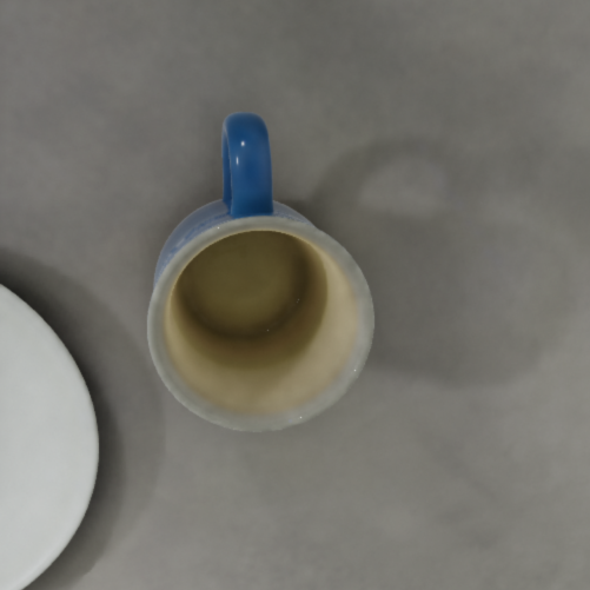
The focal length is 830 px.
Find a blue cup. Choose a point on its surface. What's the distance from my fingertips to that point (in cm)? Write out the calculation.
Where the fingertips would meet: at (298, 444), depth: about 9.6 cm
Blue cup: at (217, 318), depth: about 28.5 cm
Forward = object depth - fingertip depth = 28.5 - 9.6 = 18.9 cm
Right of the fingertips: about -4.6 cm
Down from the fingertips: about -2.0 cm
Distance = sqrt(forward^2 + right^2 + down^2) = sqrt(18.9^2 + (-4.6)^2 + (-2.0)^2) = 19.6 cm
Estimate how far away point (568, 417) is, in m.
0.34
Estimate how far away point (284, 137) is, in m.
0.28
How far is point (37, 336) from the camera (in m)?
0.27
